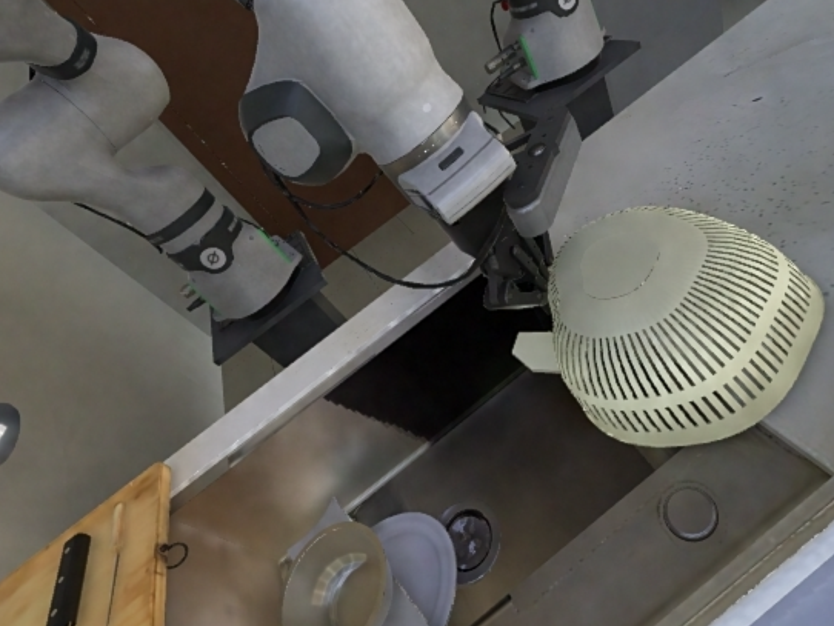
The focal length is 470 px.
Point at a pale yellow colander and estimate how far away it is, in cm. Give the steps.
Location: (659, 265)
Edges: (615, 438), (724, 221)
Size in pixels = sqrt((724 - 615)^2 + (438 - 221)^2) = 243 px
True size ≈ 19.9 cm
Depth = focal length * true size / size in pixels = 470 * 19.9 / 243 = 38.5 cm
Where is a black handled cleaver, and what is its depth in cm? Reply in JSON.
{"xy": [66, 592], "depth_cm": 53.0}
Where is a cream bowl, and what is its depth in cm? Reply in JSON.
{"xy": [354, 591], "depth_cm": 60.5}
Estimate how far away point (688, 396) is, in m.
0.35
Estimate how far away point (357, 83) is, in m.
0.31
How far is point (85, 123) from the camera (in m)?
0.58
